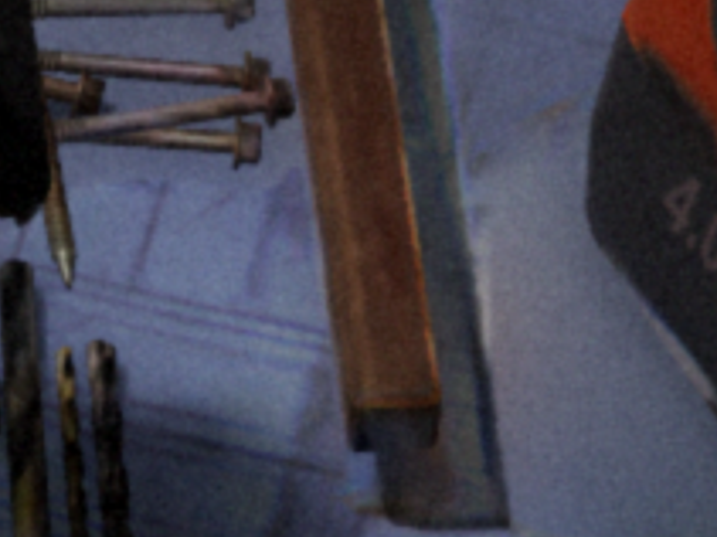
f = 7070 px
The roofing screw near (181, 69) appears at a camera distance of 162 centimetres.
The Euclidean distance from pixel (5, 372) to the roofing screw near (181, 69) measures 10 centimetres.
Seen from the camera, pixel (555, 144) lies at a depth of 163 centimetres.
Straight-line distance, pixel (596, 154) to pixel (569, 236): 3 centimetres.
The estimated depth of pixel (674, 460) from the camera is 157 centimetres.
